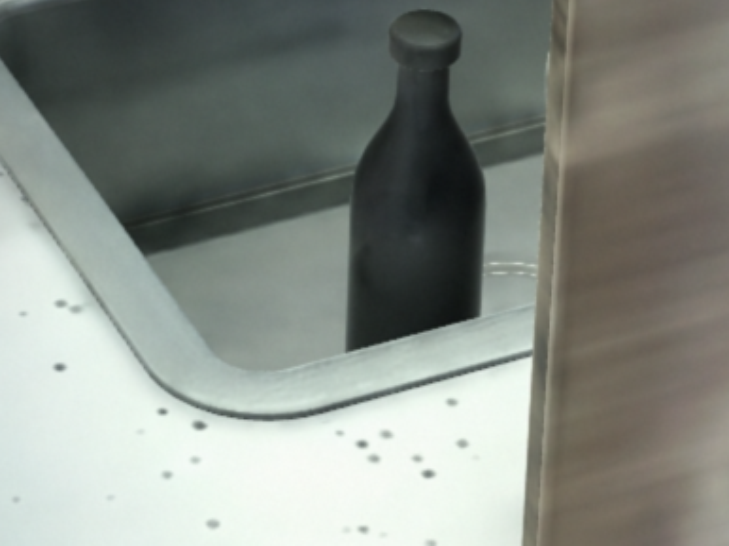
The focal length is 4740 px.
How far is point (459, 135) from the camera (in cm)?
109.5
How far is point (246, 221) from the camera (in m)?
1.200
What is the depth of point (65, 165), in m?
1.095
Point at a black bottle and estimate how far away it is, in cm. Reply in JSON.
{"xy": [427, 265], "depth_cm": 110.0}
